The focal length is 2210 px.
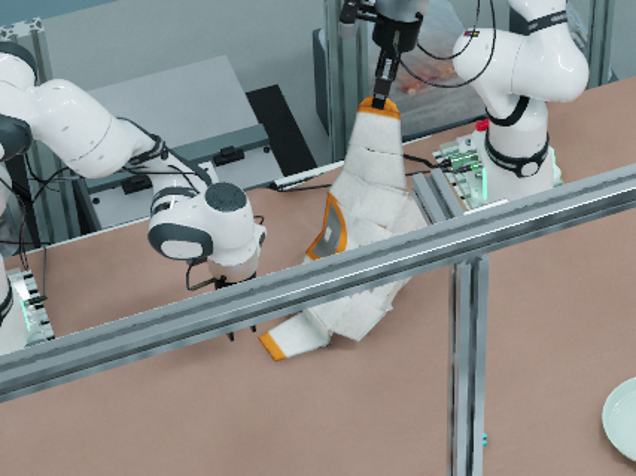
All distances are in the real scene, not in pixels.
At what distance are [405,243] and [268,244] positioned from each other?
5.032 ft

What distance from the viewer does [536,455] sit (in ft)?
12.83

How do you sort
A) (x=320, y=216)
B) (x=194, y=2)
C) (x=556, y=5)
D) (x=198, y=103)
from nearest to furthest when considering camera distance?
(x=556, y=5), (x=320, y=216), (x=198, y=103), (x=194, y=2)

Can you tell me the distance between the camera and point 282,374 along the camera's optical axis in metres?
4.05

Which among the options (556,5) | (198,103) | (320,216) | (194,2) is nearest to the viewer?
(556,5)

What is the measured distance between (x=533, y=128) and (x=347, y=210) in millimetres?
435

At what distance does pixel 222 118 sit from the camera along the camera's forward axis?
5.04 meters

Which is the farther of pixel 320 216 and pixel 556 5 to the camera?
pixel 320 216

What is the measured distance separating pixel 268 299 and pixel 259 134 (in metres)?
2.31

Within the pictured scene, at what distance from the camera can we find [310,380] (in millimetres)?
4039

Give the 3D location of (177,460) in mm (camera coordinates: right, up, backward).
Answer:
(-247, -394, -3934)

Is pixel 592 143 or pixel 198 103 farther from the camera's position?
pixel 198 103

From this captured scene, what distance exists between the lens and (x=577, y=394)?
3994 millimetres

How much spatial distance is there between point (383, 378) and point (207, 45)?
73.18 inches

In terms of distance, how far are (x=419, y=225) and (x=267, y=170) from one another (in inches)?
38.91

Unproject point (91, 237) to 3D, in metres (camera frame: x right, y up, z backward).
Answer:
(-0.435, 0.002, -4.284)

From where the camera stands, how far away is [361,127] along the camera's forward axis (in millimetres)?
3762

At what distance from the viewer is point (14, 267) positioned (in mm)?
4242

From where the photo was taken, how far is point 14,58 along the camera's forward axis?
3.61 m

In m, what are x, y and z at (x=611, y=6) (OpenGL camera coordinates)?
(0.621, 0.490, -4.645)

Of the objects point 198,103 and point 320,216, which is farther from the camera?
point 198,103

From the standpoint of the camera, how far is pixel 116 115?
5.05m

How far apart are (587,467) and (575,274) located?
0.45m
